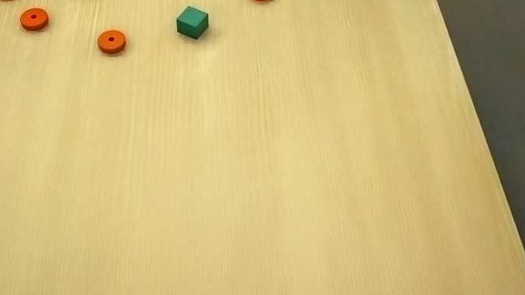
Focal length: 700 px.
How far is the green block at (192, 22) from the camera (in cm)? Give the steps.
True size ≈ 4.3 cm
Edge pixels: (178, 17), (206, 28)
Size in pixels = √((206 - 178)² + (28 - 17)²) = 30 px
Depth = focal length × true size / size in pixels = 700 × 4.3 / 30 = 100.3 cm
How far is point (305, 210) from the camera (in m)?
0.774
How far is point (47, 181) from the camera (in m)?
0.796
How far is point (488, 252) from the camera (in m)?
0.741
